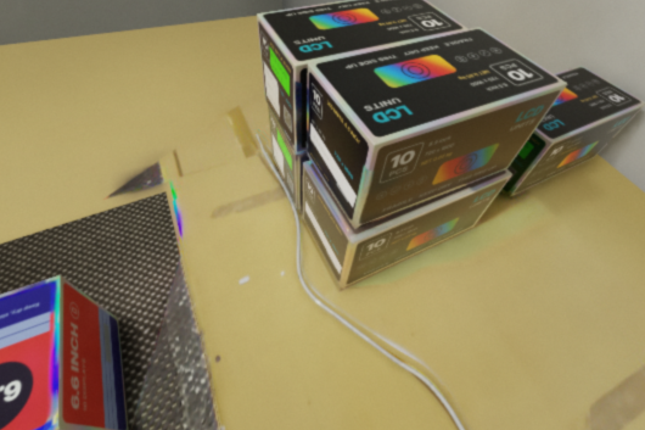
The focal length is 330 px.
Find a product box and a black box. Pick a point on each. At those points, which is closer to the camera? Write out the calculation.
Product box: at (391, 241), depth ≈ 30.4 cm
Black box: at (475, 117), depth ≈ 22.6 cm
Depths: 22.6 < 30.4
Closer to the camera: black box
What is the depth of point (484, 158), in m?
0.28
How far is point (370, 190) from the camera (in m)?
0.24
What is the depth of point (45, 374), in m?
0.20
